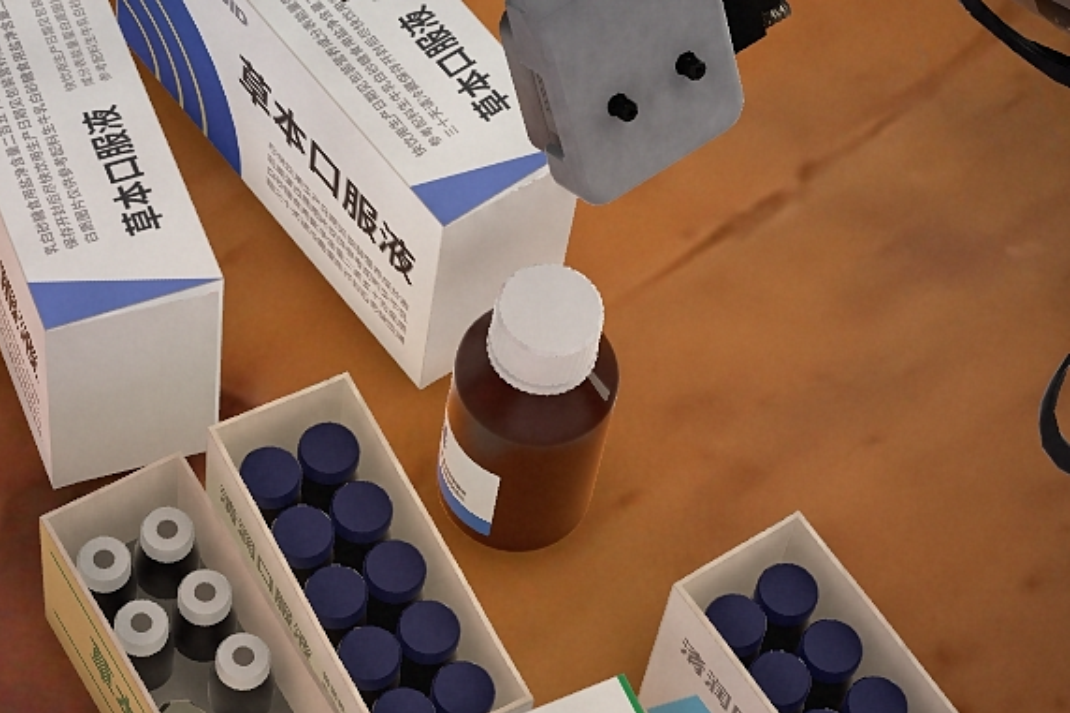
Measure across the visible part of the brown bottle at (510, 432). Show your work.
Actual size: about 4.2 cm
Opposite edges: (443, 419), (602, 451)
Apparent size = sqrt((602 - 443)^2 + (451 - 419)^2) = 162 px
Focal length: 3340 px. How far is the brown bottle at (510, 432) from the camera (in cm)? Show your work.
Depth = focal length * actual size / apparent size = 3340 * 4.2 / 162 = 86.6 cm
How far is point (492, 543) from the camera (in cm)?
90.3
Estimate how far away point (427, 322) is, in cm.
89.9
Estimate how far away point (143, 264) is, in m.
0.84
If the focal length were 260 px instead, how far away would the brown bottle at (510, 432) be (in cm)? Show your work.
Depth = focal length * actual size / apparent size = 260 * 4.2 / 162 = 6.7 cm
